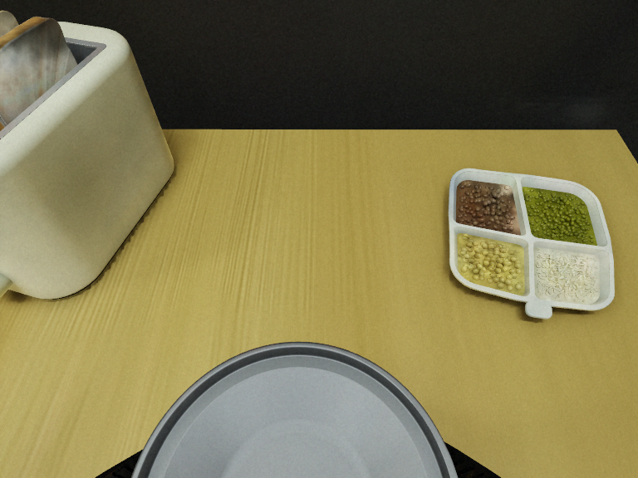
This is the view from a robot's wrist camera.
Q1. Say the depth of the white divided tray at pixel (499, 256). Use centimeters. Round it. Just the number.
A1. 42

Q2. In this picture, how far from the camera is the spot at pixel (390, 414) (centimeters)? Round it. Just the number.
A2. 9

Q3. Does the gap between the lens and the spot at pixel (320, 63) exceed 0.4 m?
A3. Yes.

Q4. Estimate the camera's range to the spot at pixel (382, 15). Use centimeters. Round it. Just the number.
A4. 54

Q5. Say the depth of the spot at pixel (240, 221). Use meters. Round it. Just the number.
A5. 0.47

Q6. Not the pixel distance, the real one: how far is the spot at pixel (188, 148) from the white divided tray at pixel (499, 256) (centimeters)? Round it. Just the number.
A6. 40

